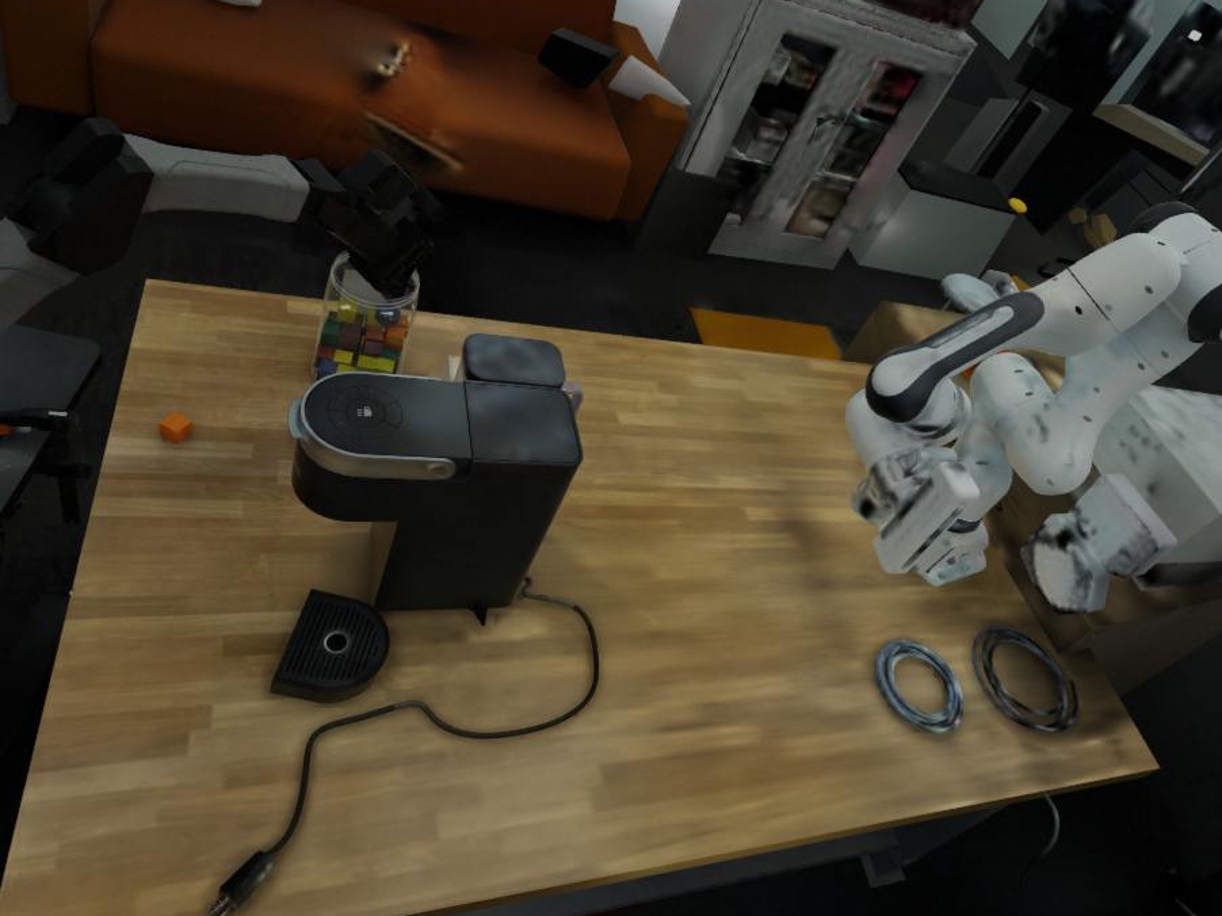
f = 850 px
So which is further, the black cable coil at [1009, 632] or the power cord?
The black cable coil
How much is the width of the black drip tray? [centimetres] A rough figure will do.
11 centimetres
Does the black coffee maker measure less than 65 centimetres from side to side?
Yes
